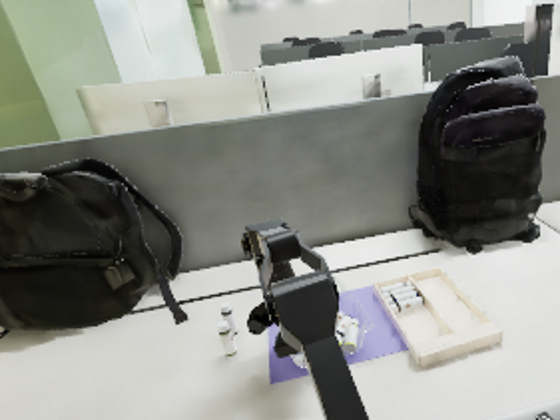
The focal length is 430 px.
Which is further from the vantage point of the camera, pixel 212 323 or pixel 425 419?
pixel 212 323

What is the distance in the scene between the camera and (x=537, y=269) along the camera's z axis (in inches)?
37.20

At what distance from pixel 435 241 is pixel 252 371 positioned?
0.643m

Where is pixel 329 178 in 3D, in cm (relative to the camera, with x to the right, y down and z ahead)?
(16.3, -8.4, 124.5)

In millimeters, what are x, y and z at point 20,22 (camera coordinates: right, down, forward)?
(-905, -678, 1969)

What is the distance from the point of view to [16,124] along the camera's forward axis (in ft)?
6.605

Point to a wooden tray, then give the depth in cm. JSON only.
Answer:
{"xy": [455, 321], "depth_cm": 84.0}

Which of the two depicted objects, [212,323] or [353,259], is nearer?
[212,323]

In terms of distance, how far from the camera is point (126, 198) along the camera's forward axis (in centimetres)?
117.1

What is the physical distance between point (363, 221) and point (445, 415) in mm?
720

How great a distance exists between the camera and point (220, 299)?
1143 mm

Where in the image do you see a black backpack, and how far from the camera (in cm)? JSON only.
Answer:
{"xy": [50, 237], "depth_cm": 106.8}

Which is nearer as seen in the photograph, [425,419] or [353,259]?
[425,419]

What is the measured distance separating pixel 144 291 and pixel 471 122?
95.9cm

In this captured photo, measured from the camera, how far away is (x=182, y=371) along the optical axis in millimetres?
915

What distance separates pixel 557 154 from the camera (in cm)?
121.4

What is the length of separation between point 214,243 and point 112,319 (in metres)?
0.317

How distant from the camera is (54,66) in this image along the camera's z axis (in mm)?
2144

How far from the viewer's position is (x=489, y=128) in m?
1.017
